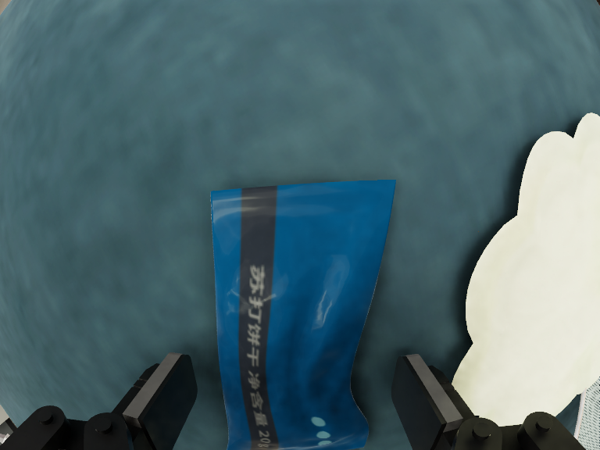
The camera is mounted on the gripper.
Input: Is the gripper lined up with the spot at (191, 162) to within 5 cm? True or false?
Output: False
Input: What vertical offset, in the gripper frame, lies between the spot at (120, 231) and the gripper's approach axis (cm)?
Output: Up 5.3 cm
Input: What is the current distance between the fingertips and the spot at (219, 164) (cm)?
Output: Approximately 7.9 cm
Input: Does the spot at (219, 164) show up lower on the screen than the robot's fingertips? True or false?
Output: False
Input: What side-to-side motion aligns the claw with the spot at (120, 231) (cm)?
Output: Left 6.6 cm
